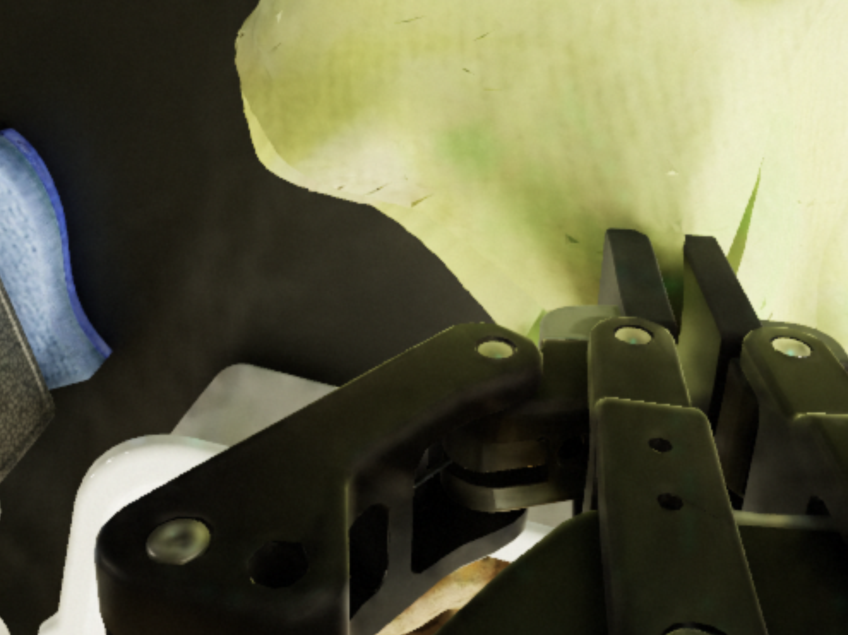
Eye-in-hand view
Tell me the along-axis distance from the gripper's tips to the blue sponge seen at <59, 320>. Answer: ~199 millimeters
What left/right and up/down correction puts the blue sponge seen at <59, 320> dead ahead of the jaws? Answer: left by 215 millimeters, then down by 119 millimeters
